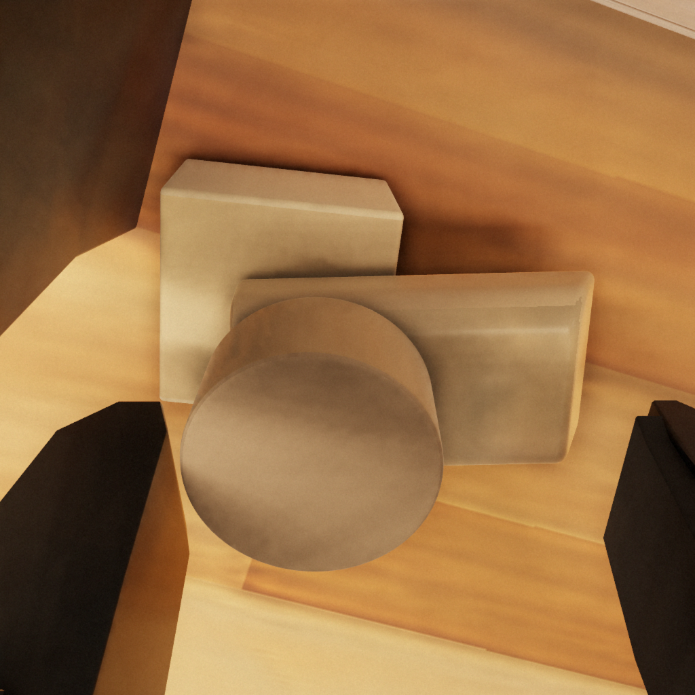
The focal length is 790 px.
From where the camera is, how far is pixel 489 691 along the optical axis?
6.00 inches

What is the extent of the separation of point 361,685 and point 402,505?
0.085m

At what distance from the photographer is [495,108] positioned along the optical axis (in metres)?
0.105

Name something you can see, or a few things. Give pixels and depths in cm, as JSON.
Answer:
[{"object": "wooden dowel", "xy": [339, 429], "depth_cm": 7.8}]

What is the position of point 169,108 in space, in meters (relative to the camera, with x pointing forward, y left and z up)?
(0.105, 0.024, 0.032)

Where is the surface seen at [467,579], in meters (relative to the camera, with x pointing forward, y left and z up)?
(0.140, -0.021, -0.041)

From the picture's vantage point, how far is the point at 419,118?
105 millimetres

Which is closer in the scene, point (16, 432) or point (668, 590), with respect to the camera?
point (668, 590)

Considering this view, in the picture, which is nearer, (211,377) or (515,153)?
(211,377)

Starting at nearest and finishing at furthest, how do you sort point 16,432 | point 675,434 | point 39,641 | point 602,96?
point 39,641 < point 675,434 < point 602,96 < point 16,432

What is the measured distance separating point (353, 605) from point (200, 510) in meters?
0.070

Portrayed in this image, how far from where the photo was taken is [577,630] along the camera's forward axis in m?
0.145

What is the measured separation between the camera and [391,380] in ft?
0.247

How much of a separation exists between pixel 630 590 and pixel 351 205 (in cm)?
5.4

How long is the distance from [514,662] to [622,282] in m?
0.077

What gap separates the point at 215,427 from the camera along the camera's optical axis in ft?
0.255

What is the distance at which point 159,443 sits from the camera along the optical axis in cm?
8.1

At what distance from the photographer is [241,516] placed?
0.271 ft
